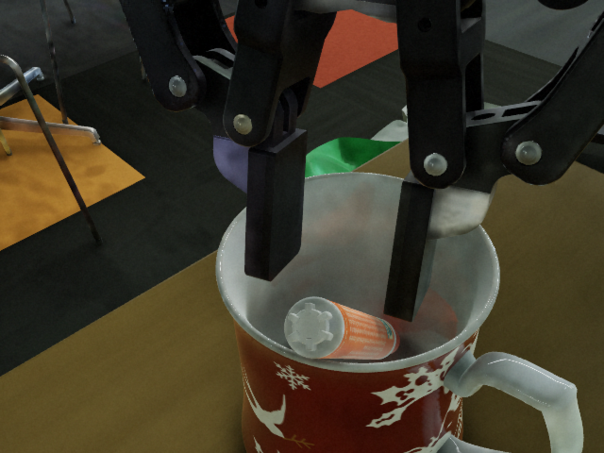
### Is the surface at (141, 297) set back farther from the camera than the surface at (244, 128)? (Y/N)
Y

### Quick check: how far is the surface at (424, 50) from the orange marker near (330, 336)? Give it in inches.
3.0 inches

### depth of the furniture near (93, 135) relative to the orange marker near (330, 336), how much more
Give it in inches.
63.6 inches

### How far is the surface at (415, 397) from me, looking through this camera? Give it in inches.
8.1 inches

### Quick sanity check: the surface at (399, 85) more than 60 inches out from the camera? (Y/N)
Y

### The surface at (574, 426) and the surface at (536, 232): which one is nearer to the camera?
the surface at (574, 426)

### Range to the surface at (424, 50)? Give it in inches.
5.2 inches

